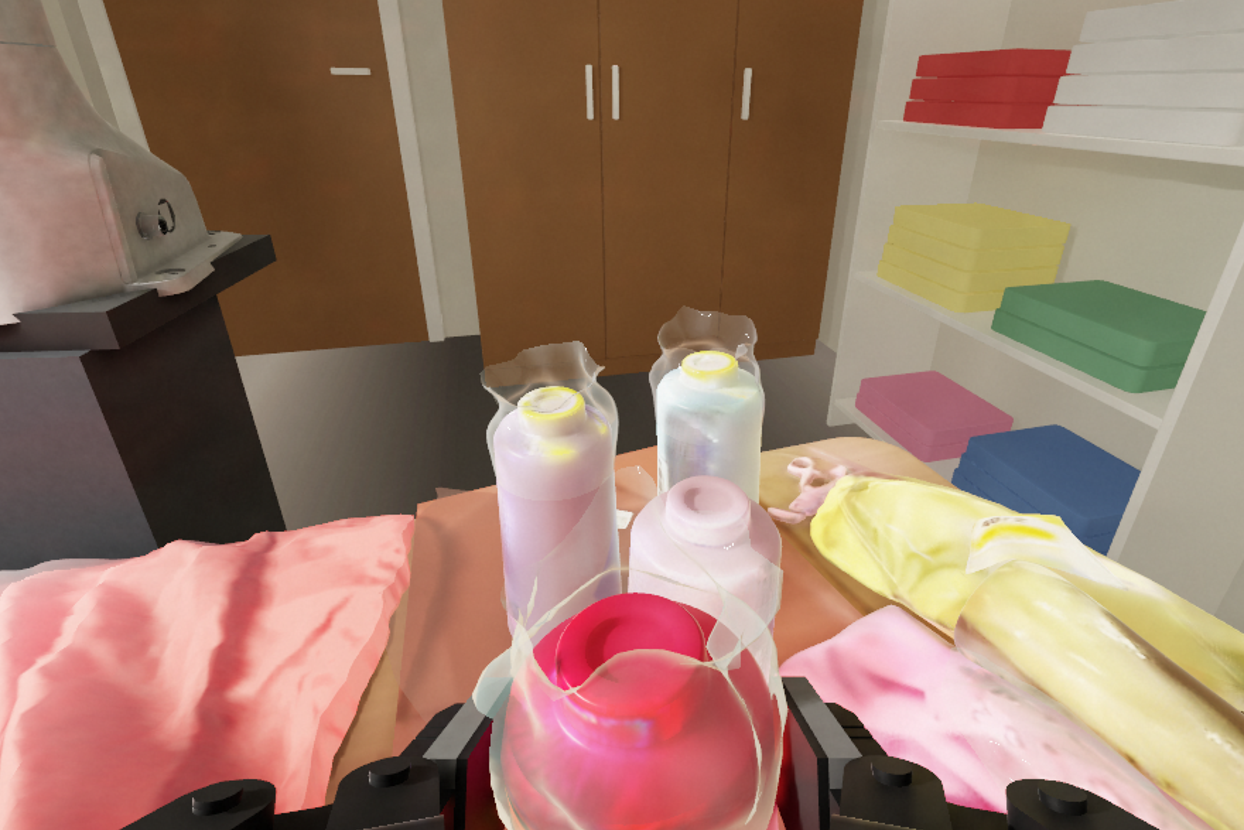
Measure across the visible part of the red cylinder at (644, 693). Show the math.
Actual span ≈ 5.2 cm
Edge pixels: (473, 700), (783, 689)
Span in the image = sqrt((783 - 473)^2 + (700 - 689)^2) = 310 px
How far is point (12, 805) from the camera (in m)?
0.18
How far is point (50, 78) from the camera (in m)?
0.35
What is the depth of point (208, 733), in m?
0.22
